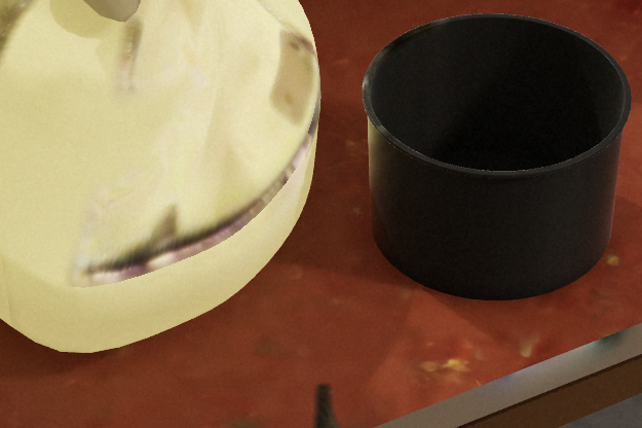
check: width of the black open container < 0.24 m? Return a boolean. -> True
